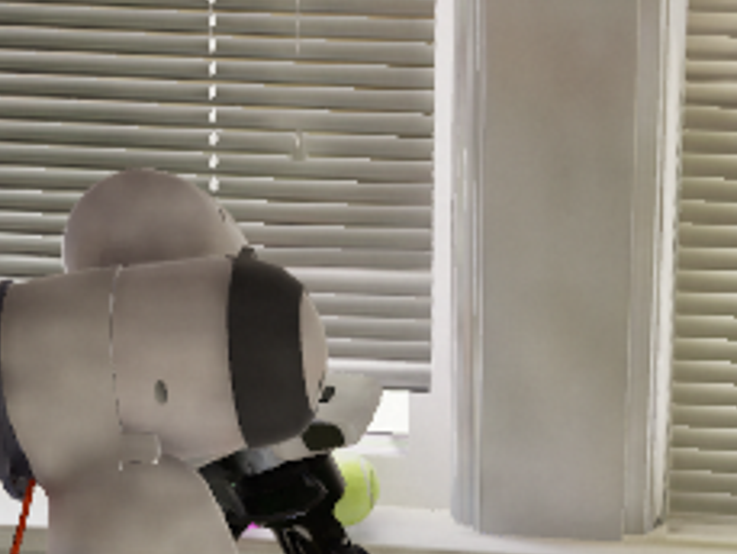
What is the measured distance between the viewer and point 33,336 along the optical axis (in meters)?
1.701

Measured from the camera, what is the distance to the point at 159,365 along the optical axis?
1689 mm

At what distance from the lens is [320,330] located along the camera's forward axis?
1727 mm

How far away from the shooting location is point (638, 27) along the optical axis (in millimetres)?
2413

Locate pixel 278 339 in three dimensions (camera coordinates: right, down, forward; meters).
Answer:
(-0.049, 0.034, 1.691)

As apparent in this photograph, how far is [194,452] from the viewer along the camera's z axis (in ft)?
5.653

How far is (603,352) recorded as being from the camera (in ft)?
8.144

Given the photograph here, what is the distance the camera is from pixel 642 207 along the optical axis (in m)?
2.459

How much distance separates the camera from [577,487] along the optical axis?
2.520 m

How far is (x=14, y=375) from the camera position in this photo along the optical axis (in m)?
1.700

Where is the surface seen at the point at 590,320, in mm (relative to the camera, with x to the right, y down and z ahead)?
(178, 35, 2476)

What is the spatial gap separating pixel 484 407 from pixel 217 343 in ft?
2.767

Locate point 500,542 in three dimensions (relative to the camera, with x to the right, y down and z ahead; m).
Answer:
(0.108, 0.218, 2.527)
